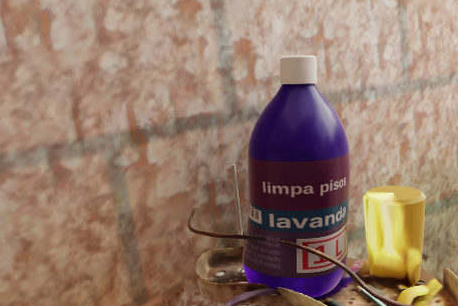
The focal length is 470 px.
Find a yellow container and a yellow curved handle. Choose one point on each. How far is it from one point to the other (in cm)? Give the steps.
Yellow container: pixel (388, 229), depth ≈ 45.8 cm
Yellow curved handle: pixel (404, 295), depth ≈ 44.0 cm
Offset in the image plane ≈ 6.1 cm
Depth offset = 45.8 − 44.0 = 1.8 cm
Total distance = √(offset in the image plane² + depth offset²) = √(6.1² + 1.8²) = 6.4 cm
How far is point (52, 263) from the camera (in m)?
0.48
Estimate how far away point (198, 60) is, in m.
0.53
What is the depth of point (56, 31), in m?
0.46
